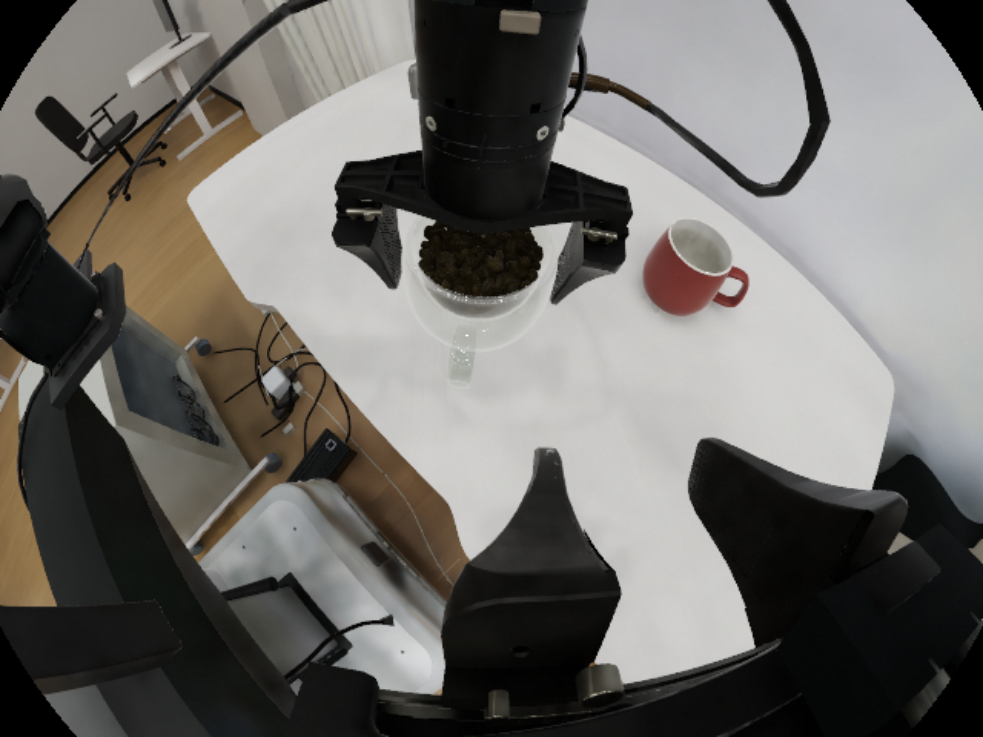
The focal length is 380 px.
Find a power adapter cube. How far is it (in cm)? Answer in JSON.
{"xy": [272, 384], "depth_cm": 107.8}
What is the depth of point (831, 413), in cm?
36.8
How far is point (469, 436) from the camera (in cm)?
36.5
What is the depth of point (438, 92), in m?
0.103
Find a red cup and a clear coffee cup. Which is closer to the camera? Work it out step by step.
Red cup: pixel (688, 251), depth ≈ 41.4 cm
Clear coffee cup: pixel (481, 329), depth ≈ 21.4 cm
Depths: 21.4 < 41.4
Closer to the camera: clear coffee cup
